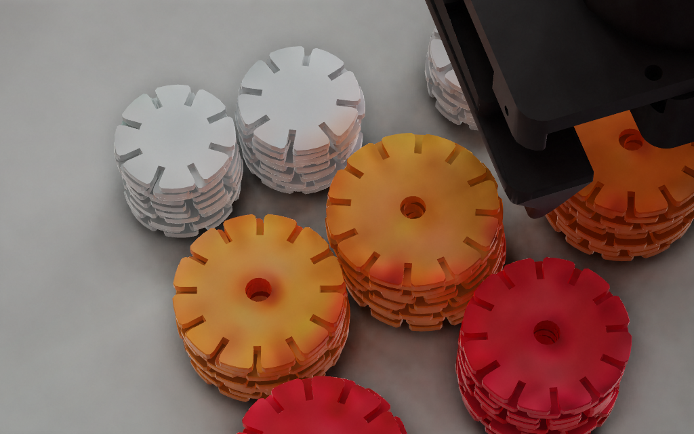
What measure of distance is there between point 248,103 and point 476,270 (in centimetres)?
7.7

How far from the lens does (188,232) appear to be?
1.686ft

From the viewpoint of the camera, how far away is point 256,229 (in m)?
0.488

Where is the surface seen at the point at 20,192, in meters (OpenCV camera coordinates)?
(-0.092, -0.007, 0.524)

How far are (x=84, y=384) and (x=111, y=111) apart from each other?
84 millimetres

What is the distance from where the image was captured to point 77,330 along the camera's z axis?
1.653ft

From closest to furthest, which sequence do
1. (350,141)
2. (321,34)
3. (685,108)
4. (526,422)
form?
(685,108) → (526,422) → (350,141) → (321,34)

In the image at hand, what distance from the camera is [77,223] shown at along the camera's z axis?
519 mm

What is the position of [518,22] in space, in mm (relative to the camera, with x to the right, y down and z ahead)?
(38, -43, 410)

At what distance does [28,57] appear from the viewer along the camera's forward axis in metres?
0.544

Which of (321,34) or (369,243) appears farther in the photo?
(321,34)

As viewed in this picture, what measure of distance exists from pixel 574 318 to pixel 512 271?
0.066 ft

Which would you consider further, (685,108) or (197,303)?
(197,303)

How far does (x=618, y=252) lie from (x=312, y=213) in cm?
8.5

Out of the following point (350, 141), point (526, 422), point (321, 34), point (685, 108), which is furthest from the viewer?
point (321, 34)

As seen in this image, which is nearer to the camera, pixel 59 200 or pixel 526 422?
pixel 526 422

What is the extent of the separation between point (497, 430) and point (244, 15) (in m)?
0.152

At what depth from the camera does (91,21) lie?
55.0cm

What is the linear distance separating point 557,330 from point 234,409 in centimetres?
8.8

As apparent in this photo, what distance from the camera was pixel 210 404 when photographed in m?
0.493

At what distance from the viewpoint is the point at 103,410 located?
49.3cm

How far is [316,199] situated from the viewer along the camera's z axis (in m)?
0.521

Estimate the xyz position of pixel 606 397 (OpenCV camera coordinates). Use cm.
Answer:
(6.5, 4.5, 46.8)
